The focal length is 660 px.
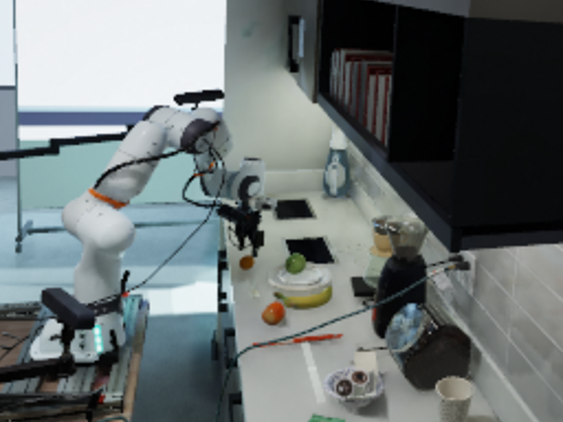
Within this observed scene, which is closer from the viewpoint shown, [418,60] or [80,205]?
[418,60]

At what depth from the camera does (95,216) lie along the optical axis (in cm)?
187.1

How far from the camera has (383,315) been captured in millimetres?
2020

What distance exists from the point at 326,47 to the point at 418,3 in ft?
3.446

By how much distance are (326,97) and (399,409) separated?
983 mm

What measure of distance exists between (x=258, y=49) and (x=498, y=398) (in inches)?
78.57

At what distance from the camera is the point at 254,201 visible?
7.894ft

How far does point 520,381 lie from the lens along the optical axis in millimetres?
1572

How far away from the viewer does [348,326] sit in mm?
2125

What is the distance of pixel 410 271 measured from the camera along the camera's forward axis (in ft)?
6.507

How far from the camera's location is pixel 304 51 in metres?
2.486

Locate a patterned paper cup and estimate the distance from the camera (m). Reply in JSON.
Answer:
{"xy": [449, 407], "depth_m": 1.578}

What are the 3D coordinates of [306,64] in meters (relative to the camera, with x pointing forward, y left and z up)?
(2.437, -0.084, 0.536)

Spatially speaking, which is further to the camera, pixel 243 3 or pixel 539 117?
pixel 243 3

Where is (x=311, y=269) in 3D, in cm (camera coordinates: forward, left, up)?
(249.0, -11.3, -20.2)

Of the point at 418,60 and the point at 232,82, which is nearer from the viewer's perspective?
the point at 418,60

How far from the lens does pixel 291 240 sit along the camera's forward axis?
2787 mm

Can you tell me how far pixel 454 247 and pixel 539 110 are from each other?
0.267 m
